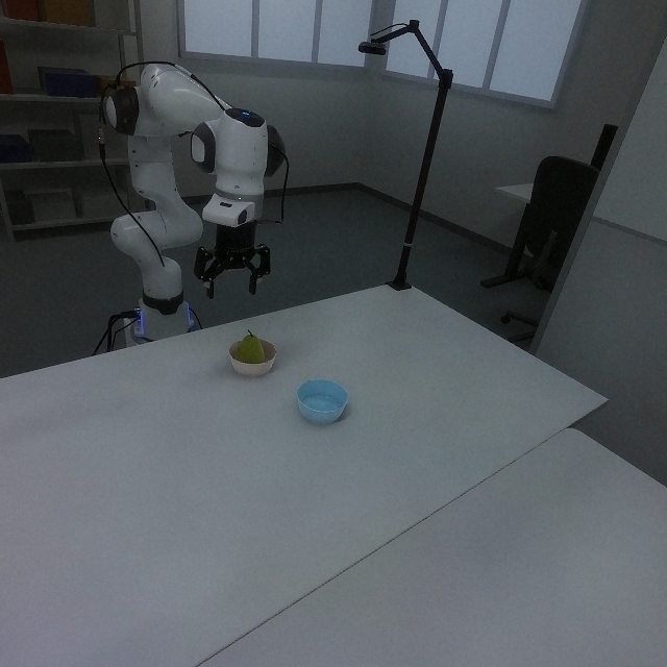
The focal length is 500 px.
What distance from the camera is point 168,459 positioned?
985 mm

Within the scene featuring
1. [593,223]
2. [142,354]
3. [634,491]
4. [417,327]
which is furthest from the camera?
[593,223]

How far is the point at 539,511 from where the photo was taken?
979 mm

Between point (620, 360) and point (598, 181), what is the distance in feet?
2.06

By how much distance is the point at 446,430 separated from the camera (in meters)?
1.15

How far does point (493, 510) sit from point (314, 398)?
460 millimetres

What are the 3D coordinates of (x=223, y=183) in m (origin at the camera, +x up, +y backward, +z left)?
(0.265, -0.885, 0.195)

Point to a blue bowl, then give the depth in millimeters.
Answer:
(316, 402), 1180 millimeters

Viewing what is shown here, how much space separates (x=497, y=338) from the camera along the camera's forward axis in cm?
155.6

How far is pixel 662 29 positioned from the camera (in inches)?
57.49

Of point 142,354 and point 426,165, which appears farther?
point 426,165

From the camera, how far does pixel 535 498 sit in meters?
1.00

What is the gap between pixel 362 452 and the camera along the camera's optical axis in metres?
1.06

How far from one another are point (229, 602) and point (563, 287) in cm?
163.9

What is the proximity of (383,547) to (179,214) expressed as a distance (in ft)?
3.33

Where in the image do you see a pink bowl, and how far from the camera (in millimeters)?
(272, 351), 1291 millimeters

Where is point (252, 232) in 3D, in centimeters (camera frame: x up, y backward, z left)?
(19.1, -94.7, 15.3)

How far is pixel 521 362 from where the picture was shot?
1.45m

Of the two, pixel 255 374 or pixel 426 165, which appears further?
pixel 426 165
